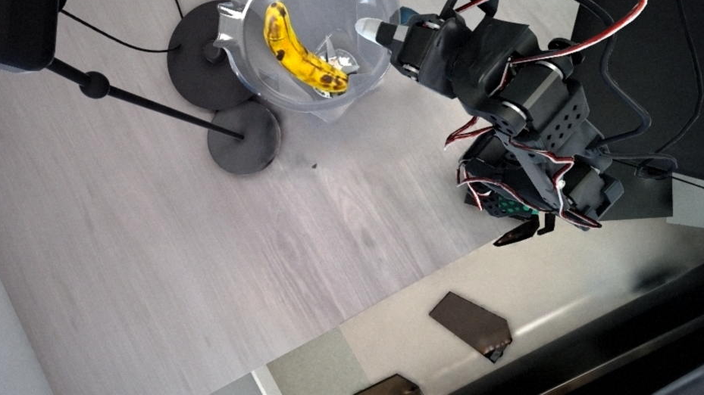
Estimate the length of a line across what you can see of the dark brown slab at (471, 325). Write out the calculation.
Real size ≈ 11.9 cm
Opposite edges: (462, 339), (484, 308)
Size in the image = sqrt((484 - 462)^2 + (339 - 308)^2) = 38 px
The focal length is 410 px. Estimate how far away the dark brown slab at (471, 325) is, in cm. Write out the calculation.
Distance = focal length * real size / size in the image = 410 * 11.9 / 38 = 128.4 cm
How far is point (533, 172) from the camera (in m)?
0.314
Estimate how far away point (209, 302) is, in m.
0.651
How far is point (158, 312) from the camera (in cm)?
66.6
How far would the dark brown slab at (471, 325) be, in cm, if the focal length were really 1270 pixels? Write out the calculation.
Distance = focal length * real size / size in the image = 1270 * 11.9 / 38 = 397.7 cm
